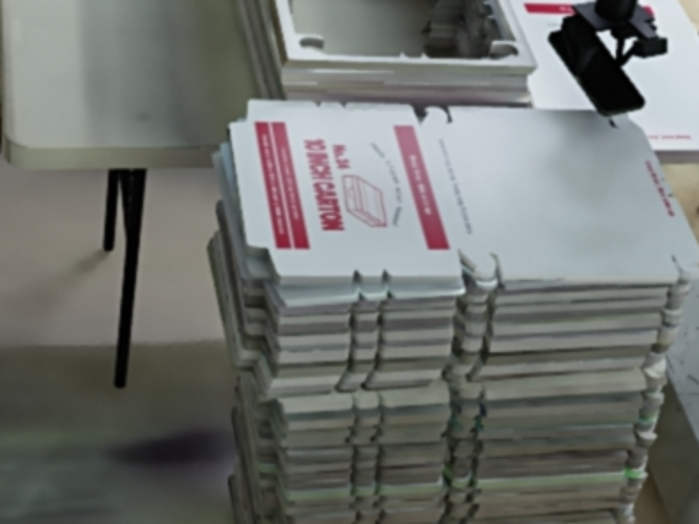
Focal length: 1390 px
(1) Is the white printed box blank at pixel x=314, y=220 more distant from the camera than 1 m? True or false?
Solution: True.
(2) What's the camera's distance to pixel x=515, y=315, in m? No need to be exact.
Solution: 1.9 m.
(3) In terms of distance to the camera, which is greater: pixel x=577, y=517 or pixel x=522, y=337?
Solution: Pixel x=577, y=517.
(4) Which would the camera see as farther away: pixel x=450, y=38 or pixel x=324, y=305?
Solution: Pixel x=450, y=38.
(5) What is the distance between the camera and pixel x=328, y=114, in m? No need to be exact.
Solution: 2.0 m.
